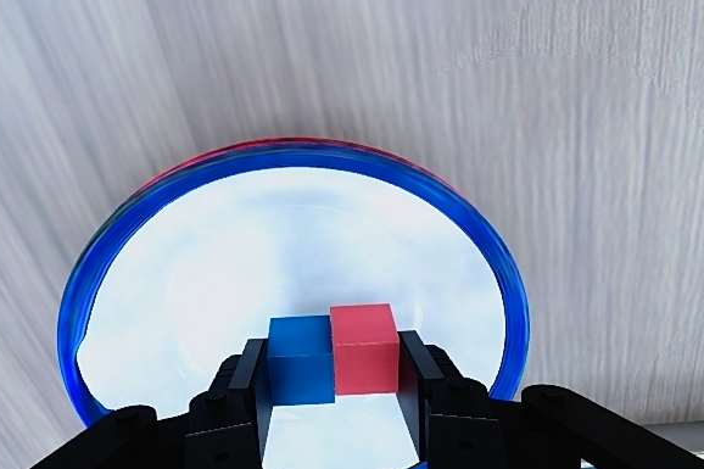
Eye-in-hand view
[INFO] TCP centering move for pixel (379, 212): right: 0.015m; up: 0.048m
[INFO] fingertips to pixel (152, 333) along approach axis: 0.020m
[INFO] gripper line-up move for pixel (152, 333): left: 0.063m; up: 0.005m
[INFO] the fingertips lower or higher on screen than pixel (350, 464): higher
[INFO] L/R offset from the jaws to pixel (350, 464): right: 0.008m
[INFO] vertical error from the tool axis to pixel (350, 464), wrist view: down: 0.051m
